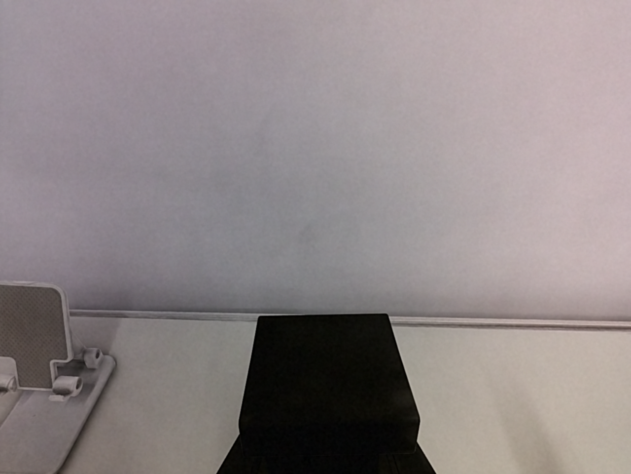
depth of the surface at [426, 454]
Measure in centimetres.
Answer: Around 32.7 centimetres.
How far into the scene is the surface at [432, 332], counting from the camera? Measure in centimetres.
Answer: Around 43.3 centimetres.
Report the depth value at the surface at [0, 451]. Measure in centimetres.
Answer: Around 30.8 centimetres.
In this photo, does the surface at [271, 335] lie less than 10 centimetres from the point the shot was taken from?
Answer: Yes.
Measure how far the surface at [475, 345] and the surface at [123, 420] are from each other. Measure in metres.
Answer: Around 0.359 metres.
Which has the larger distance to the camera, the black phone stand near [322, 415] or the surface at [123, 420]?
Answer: The surface at [123, 420].
